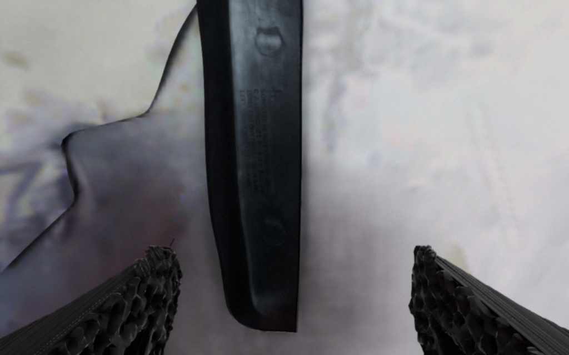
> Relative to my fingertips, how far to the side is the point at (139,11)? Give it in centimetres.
5.5 to the left
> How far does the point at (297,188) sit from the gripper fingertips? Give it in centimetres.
5.1
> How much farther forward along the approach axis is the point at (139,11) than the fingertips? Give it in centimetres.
6.1
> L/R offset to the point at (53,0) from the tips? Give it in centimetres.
7.7 to the left
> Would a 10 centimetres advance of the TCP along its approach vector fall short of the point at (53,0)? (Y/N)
N.
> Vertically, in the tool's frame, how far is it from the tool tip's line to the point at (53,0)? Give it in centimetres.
6.6 up
